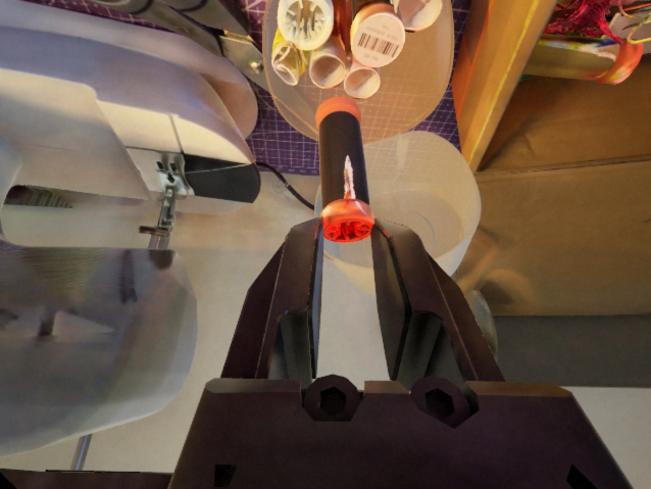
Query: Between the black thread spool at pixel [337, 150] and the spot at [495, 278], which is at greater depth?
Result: The spot at [495, 278]
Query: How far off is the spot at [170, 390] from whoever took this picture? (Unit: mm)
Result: 149 millimeters
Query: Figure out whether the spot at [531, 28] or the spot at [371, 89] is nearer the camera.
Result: The spot at [531, 28]
